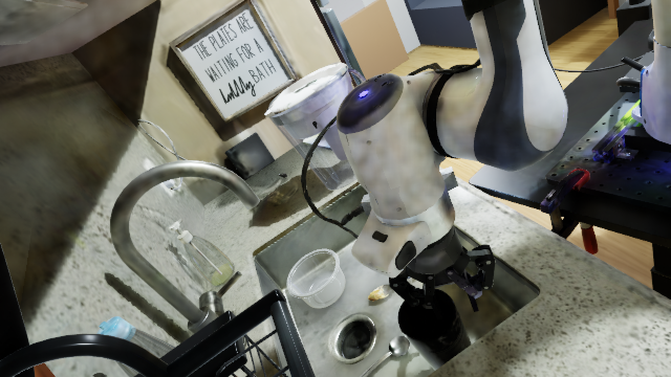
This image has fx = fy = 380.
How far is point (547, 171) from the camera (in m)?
0.69
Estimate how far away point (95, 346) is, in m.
0.19
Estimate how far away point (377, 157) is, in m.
0.36
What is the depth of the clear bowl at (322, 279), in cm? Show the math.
Physical size ≈ 13.0 cm
Edges: (305, 301), (333, 252)
Size in the image = √((333 - 305)² + (301 - 252)²) = 56 px
Distance from the camera = focal length · physical size / size in the image = 380 · 13.0 / 56 = 88.2 cm
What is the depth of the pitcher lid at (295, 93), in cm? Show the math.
Physical size ≈ 20.9 cm
Edges: (267, 110), (345, 63)
Size in the image = √((345 - 267)² + (110 - 63)²) = 91 px
Distance from the camera = focal length · physical size / size in the image = 380 · 20.9 / 91 = 87.3 cm
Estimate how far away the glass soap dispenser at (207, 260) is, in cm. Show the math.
Physical size ≈ 6.3 cm
Edges: (198, 270), (218, 249)
Size in the image = √((218 - 198)² + (270 - 249)²) = 29 px
Distance from the camera = focal length · physical size / size in the image = 380 · 6.3 / 29 = 82.6 cm
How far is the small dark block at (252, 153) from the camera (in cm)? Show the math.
Physical size ≈ 12.7 cm
Edges: (234, 166), (266, 145)
Size in the image = √((266 - 234)² + (166 - 145)²) = 38 px
Distance from the camera = focal length · physical size / size in the image = 380 · 12.7 / 38 = 127.0 cm
